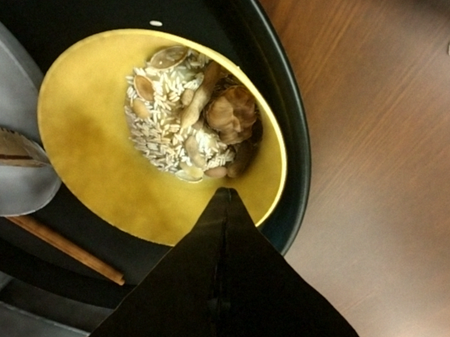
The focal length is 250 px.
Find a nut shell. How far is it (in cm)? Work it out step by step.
Position in the image: (147, 91)
Endpoints: (143, 75), (145, 101)
Apparent size = sqrt((145 - 143)^2 + (101 - 75)^2) = 26 px
Physical size ≈ 1.4 cm
Distance = focal length * physical size / apparent size = 250 * 1.4 / 26 = 13.5 cm
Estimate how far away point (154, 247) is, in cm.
23.4
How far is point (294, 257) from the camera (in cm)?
21.9
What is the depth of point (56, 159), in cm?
13.0
